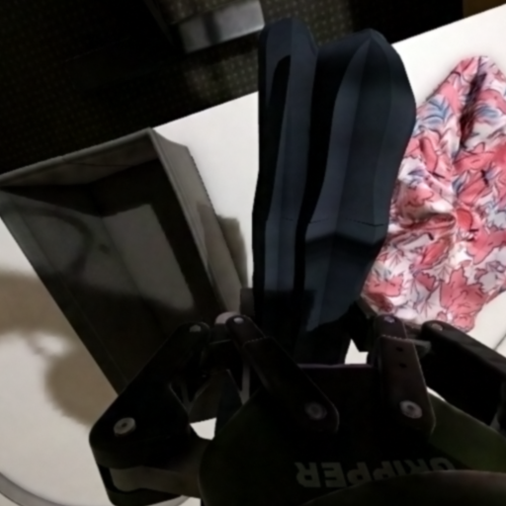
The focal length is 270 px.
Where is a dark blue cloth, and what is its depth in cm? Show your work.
Pixel: (312, 176)
Opposite edges: (256, 189), (392, 194)
Apparent size = √((392 - 256)² + (194 - 189)²) = 136 px
True size ≈ 6.0 cm
Depth = focal length × true size / apparent size = 270 × 6.0 / 136 = 11.9 cm
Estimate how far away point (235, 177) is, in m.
0.333
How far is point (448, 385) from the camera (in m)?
0.115
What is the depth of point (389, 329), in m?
0.114
